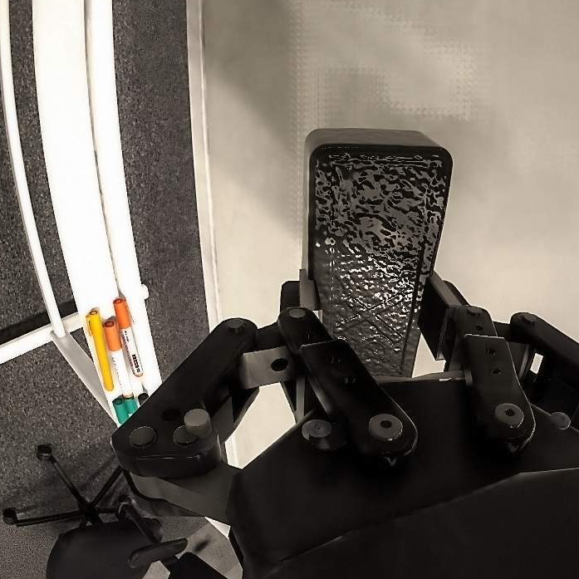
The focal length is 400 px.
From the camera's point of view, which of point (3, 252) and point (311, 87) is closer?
point (311, 87)

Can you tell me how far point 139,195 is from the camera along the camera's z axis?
1.320m

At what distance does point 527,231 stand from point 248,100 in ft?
0.621

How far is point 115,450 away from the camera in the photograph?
7.2 centimetres

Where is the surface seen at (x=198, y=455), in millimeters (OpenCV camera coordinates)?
(-17, 33, 73)

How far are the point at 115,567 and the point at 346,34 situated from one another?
66.47 inches

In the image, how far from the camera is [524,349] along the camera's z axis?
113mm

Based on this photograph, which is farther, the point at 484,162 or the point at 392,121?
the point at 392,121

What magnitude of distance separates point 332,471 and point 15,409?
5.055 feet

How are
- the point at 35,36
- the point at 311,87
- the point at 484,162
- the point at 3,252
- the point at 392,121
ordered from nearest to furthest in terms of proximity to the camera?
the point at 484,162, the point at 392,121, the point at 311,87, the point at 35,36, the point at 3,252

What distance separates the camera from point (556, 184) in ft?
0.490

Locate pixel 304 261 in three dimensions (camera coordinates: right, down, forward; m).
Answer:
(0.006, -0.011, 0.163)

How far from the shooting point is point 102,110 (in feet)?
1.301

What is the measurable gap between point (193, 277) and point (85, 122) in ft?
4.136

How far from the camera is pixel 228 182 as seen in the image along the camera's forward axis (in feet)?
0.954

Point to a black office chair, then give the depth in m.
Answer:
(114, 564), 1.157 m

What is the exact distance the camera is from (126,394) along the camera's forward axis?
1.885 ft

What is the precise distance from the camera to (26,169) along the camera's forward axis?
97.6cm
